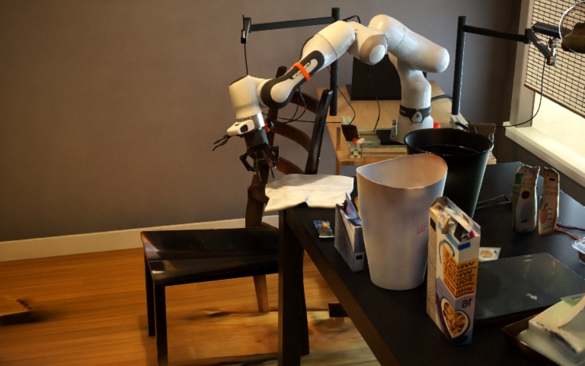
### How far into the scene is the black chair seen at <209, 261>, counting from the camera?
approximately 3.36 meters

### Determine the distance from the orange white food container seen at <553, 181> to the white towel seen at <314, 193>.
approximately 0.78 meters

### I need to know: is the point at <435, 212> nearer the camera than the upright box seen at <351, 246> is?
yes

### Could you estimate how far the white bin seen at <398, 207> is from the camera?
approximately 2.38 meters

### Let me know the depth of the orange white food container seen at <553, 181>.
approximately 2.83 meters

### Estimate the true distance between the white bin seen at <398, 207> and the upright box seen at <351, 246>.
approximately 0.27 meters

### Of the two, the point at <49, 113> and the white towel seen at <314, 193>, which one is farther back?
the point at <49, 113>

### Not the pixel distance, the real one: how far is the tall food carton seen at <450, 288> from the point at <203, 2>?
approximately 2.36 meters

